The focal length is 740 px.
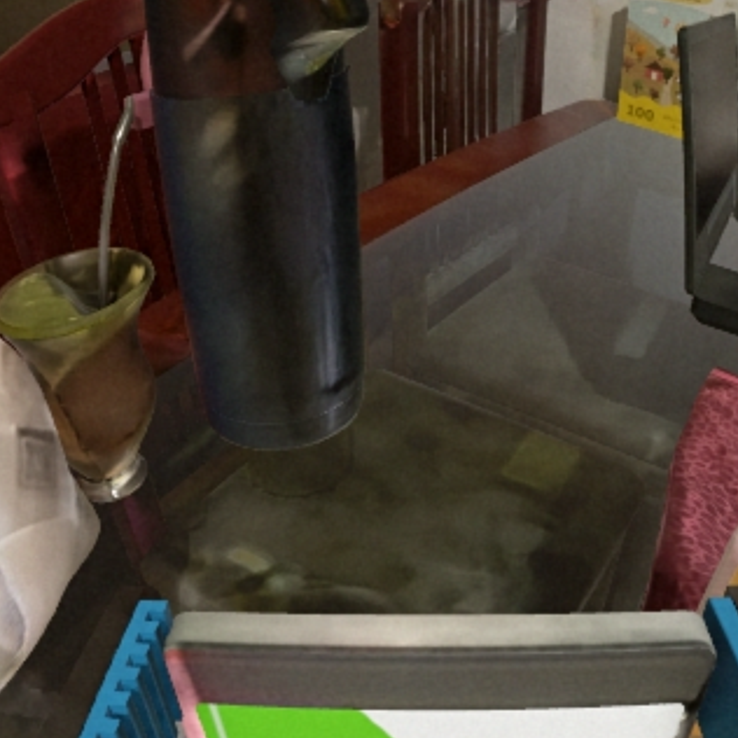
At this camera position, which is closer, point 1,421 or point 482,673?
point 482,673

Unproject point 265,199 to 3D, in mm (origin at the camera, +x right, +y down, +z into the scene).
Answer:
(-54, -89, 377)

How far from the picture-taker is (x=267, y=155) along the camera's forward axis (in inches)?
14.36

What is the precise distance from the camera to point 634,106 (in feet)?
3.76

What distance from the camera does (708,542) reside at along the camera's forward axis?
13.85 inches

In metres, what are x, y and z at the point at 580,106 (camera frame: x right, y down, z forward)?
(0.372, -0.492, 1.257)

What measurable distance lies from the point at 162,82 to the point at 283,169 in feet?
0.26

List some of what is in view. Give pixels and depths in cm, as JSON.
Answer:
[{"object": "black thermos flask", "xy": [290, 255], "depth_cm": 39.7}, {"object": "chair", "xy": [3, 106], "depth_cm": 51.8}]

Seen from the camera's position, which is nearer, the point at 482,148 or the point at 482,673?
the point at 482,673

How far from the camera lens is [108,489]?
1.436ft

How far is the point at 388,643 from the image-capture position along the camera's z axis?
0.267 ft

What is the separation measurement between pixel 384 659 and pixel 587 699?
0.03 meters

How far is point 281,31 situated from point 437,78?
738 mm

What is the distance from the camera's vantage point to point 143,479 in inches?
17.76

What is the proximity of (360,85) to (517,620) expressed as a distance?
170.8cm

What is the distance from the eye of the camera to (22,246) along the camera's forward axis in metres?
0.58

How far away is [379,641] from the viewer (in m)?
0.08
